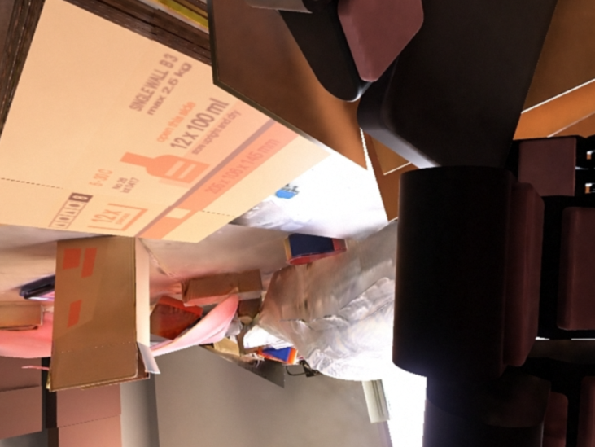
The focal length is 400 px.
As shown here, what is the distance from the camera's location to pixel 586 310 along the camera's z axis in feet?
0.24

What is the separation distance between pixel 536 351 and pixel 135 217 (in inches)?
18.04

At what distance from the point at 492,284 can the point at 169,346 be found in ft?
4.10

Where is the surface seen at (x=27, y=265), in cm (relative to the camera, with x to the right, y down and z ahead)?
(-62.3, 10.0, 92.6)

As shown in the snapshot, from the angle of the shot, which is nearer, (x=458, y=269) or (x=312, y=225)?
(x=458, y=269)

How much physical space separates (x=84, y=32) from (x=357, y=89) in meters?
0.21

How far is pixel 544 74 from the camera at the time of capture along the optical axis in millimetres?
181

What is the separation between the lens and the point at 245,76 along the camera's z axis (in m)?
0.15

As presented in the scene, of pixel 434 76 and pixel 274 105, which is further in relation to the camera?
pixel 274 105

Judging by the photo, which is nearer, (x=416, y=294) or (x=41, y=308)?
(x=416, y=294)

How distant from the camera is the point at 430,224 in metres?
0.05

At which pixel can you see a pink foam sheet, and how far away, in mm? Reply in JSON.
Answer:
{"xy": [6, 339], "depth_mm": 1206}

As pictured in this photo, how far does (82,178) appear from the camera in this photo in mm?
373

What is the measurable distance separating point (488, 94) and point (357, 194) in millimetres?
625

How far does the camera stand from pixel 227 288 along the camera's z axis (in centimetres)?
125.3

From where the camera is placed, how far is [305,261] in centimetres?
108.0

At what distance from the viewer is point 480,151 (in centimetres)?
14.4

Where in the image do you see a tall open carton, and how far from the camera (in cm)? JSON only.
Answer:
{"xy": [99, 336], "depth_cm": 75.6}

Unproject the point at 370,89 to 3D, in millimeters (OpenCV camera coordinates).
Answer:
(21, -37, 114)
